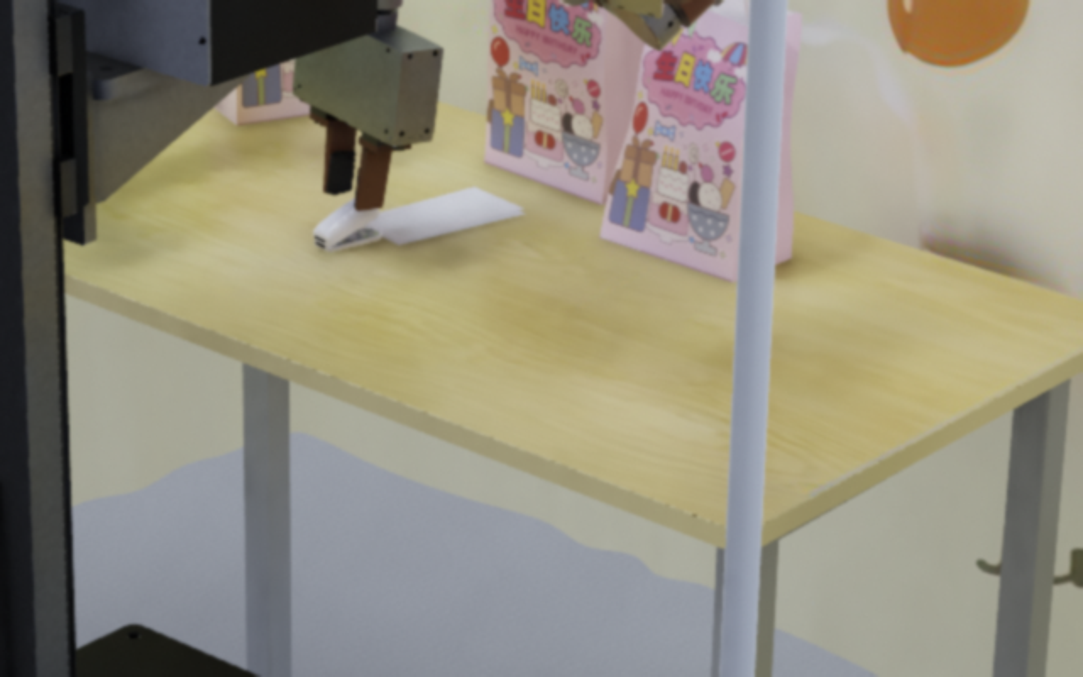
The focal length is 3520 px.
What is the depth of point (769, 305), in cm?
210.2
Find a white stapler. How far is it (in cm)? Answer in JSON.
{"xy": [337, 224], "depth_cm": 300.8}
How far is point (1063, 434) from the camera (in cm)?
295.6
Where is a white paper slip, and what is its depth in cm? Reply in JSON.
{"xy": [447, 210], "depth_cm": 310.0}
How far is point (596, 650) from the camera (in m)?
3.94
